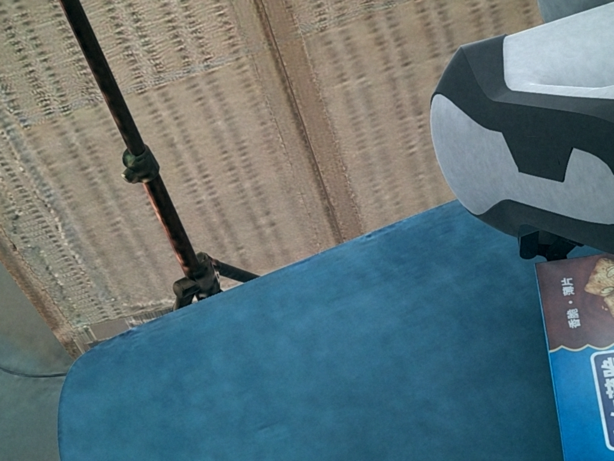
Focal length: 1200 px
- Which one is closer up, the spot at <347, 166> or the lamp stand at <193, 265>?
A) the spot at <347, 166>
B) the lamp stand at <193, 265>
- B
- depth from camera for the spot at <586, 294>
A) 1.29 m
B) 0.80 m
C) 0.30 m
D) 0.49 m
- B
- In this picture, how far from the camera is the spot at <6, 20>?
A) 1.45 m
B) 2.48 m
- A
- If I'm looking through this camera, how far away is the spot at <318, 137>?
A) 1.63 m
B) 0.77 m
- A
